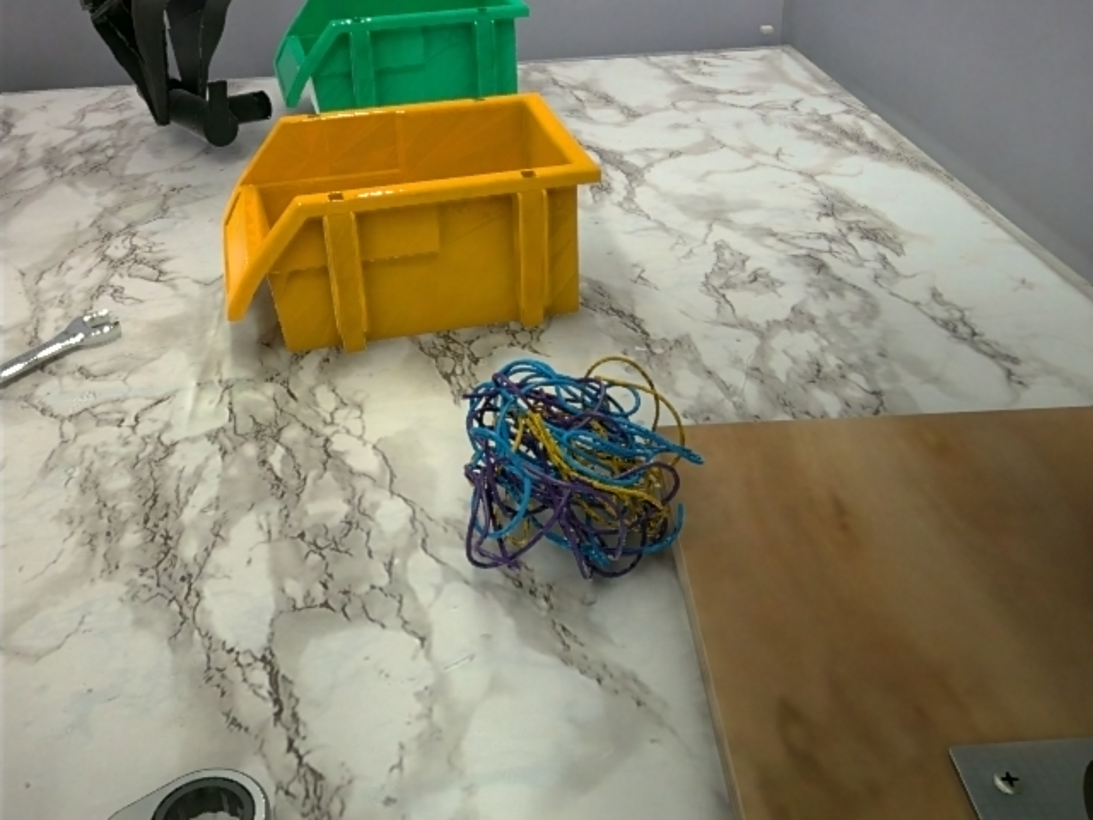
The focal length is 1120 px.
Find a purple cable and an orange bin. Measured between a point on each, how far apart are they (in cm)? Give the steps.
Purple cable: pixel (547, 527), depth ≈ 37.3 cm
Orange bin: pixel (496, 176), depth ≈ 51.5 cm
Difference across the image ≈ 14.8 cm
Depth difference = 51.5 − 37.3 = 14.2 cm
Straight-line distance = √(difference across the image² + depth difference²) = √(14.8² + 14.2²) = 20.5 cm
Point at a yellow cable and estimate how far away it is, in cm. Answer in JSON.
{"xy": [562, 468], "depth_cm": 38.5}
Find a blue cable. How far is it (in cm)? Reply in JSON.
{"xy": [668, 448], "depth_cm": 40.6}
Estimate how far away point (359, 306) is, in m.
0.529
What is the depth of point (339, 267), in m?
0.515
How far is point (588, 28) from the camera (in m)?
1.043
